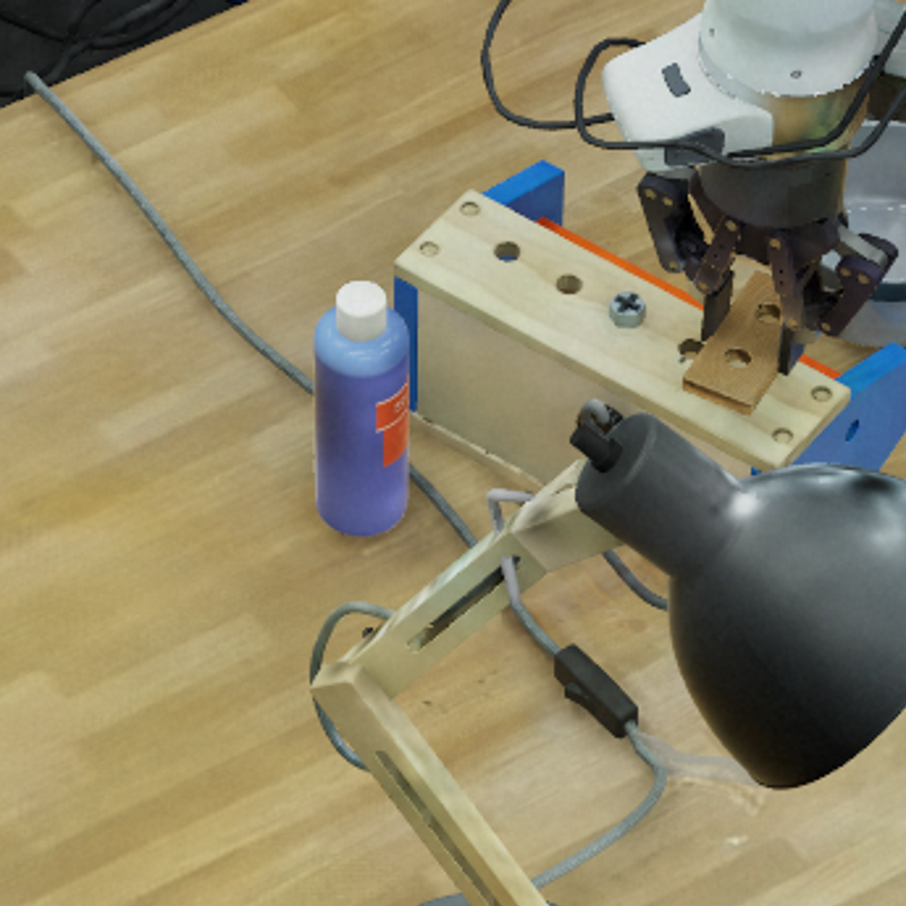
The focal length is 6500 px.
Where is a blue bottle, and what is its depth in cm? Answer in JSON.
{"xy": [347, 492], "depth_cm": 347.4}
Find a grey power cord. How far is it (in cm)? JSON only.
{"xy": [571, 676], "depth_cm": 342.1}
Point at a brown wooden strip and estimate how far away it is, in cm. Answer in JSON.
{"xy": [757, 345], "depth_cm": 338.0}
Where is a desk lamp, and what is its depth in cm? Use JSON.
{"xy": [778, 613], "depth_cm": 287.6}
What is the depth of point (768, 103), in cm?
319.3
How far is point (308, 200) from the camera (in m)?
3.669
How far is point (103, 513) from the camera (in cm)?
351.1
